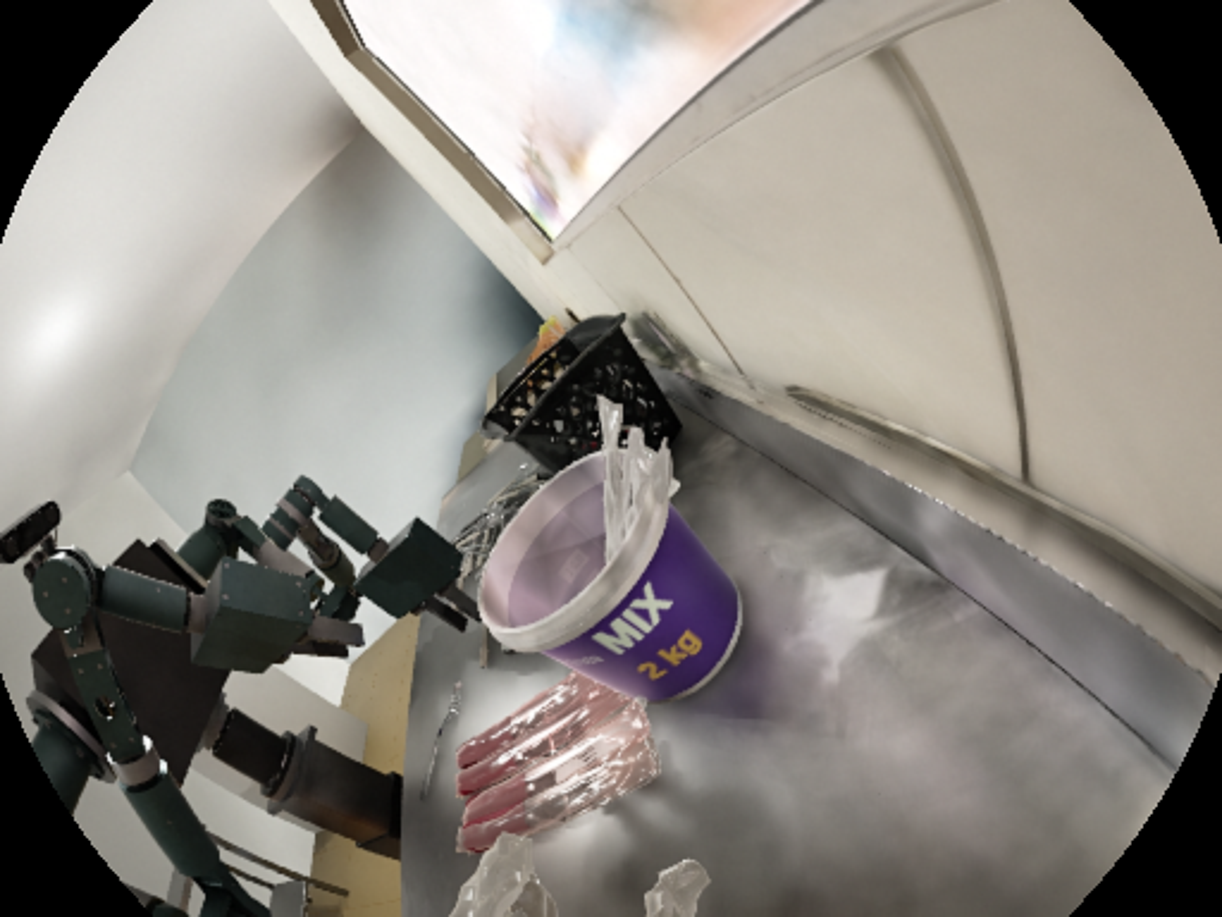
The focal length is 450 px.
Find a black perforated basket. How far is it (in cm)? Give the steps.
Position in the image: (590, 376)
Edge pixels: (513, 442), (648, 371)
Apparent span = √((648 − 513)² + (442 − 371)²) = 153 px
Actual span ≈ 21.4 cm
Distance = focal length × actual span / apparent span = 450 × 21.4 / 153 = 62.9 cm
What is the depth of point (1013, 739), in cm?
14.9
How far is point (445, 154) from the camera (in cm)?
86.0
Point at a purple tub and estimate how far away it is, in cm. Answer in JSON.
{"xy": [683, 624], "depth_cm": 31.1}
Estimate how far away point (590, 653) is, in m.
0.29
